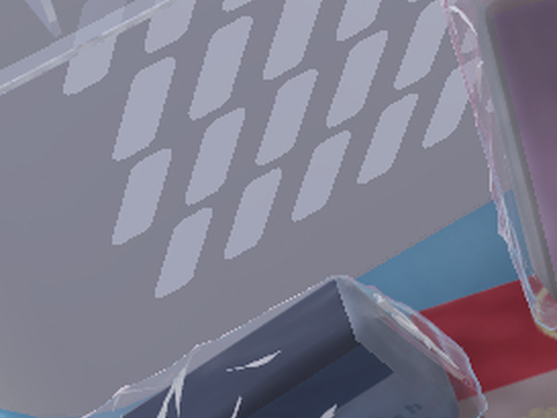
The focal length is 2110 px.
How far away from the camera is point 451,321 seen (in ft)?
1.229

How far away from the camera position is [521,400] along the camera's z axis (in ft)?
1.182

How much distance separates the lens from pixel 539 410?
0.358m

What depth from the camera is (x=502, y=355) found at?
367mm
